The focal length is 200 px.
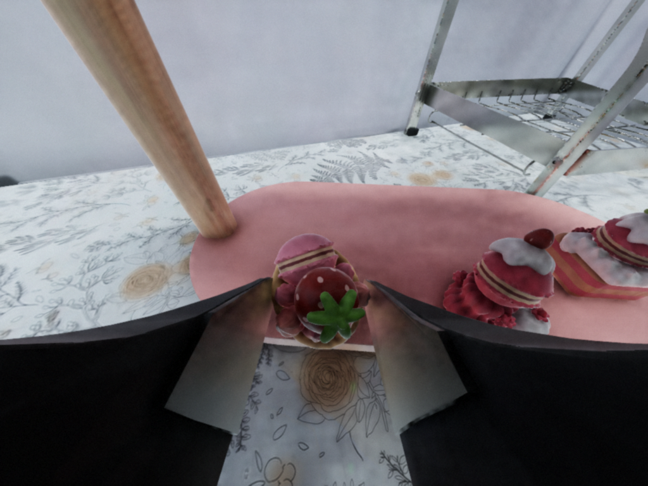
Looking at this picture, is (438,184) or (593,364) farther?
(438,184)

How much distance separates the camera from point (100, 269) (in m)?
0.19

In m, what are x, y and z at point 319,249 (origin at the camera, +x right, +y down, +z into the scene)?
(-0.002, 0.003, 0.099)

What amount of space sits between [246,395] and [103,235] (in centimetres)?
26.7

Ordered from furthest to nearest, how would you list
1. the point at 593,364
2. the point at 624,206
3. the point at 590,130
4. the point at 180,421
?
the point at 624,206, the point at 590,130, the point at 180,421, the point at 593,364

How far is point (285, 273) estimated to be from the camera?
3.83 inches

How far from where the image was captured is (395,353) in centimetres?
6.8

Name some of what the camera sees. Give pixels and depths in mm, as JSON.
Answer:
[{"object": "silver metal dish rack", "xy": [431, 95], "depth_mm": 358}, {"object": "toy strawberry pastry", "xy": [329, 297], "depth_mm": 68}]

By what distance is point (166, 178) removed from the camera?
13.1 centimetres

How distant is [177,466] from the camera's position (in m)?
0.05

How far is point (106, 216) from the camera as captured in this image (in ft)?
0.79

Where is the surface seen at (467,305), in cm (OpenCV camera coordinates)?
(8.7, 3.8, 11.9)

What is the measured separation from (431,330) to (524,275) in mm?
84

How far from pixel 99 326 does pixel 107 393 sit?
193 mm

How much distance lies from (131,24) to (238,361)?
146 mm

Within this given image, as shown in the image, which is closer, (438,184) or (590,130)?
(590,130)

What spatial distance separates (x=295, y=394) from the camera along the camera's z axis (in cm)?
12.7

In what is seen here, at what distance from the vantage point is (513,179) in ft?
0.99
